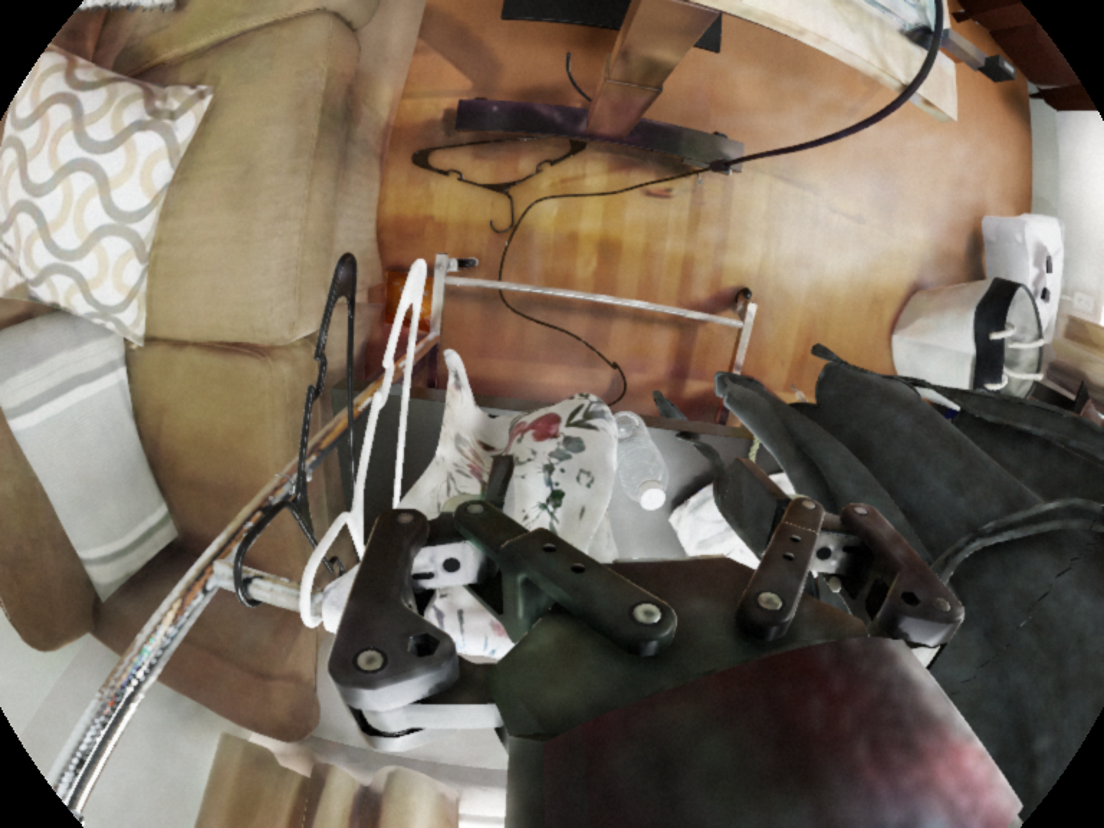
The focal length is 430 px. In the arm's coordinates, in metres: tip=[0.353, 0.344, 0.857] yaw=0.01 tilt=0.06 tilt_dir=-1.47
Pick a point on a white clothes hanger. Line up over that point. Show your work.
White clothes hanger: pixel (411, 283)
Spot straight below the gripper: (556, 281)
Offset right in the picture ≈ -0.144 m
Offset up in the picture ≈ 0.052 m
Picture right, in the arm's axes = (cos(yaw), sin(yaw)) = (cos(0.01), sin(0.01)) = (1.000, 0.010)
Picture up, in the arm's axes = (-sin(yaw), cos(yaw)) = (-0.010, 1.000)
Move = offset right × picture right + offset up × picture up = -0.144 × (1.000, 0.010) + 0.052 × (-0.010, 1.000) = (-0.145, 0.051) m
Goal = tip + move = (0.353, 0.344) + (-0.145, 0.051) = (0.208, 0.395) m
Distance to move = √((-0.145)² + 0.051²) = 0.154 m
Lined up already (within 0.02 m)? 0.154 ≥ 0.02, so no
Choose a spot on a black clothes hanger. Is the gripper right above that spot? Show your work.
Black clothes hanger: pixel (345, 279)
Spot straight below the gripper: (556, 281)
Offset right in the picture ≈ -0.215 m
Offset up in the picture ≈ 0.058 m
Picture right, in the arm's axes = (cos(yaw), sin(yaw)) = (cos(0.01), sin(0.01)) = (1.000, 0.010)
Picture up, in the arm's axes = (-sin(yaw), cos(yaw)) = (-0.010, 1.000)
Move = offset right × picture right + offset up × picture up = -0.215 × (1.000, 0.010) + 0.058 × (-0.010, 1.000) = (-0.216, 0.056) m
Goal = tip + move = (0.353, 0.344) + (-0.216, 0.056) = (0.137, 0.400) m
Distance to move = √((-0.216)² + 0.056²) = 0.223 m
Lined up (within 0.02 m)? 0.223 ≥ 0.02, so no
